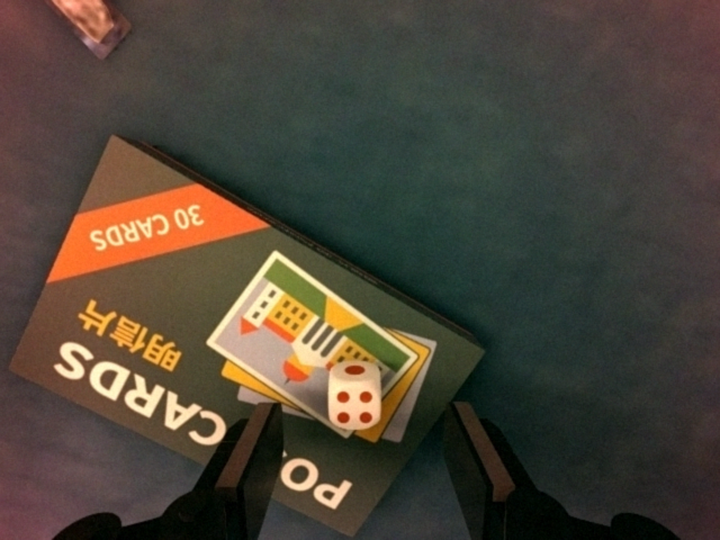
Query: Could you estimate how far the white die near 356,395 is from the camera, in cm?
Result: 11.1
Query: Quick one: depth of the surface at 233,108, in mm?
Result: 127
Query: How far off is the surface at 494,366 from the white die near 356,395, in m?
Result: 0.067
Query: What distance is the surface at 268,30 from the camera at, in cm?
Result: 12.3
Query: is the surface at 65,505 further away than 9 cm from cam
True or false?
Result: true
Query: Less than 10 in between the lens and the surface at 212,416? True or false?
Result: true
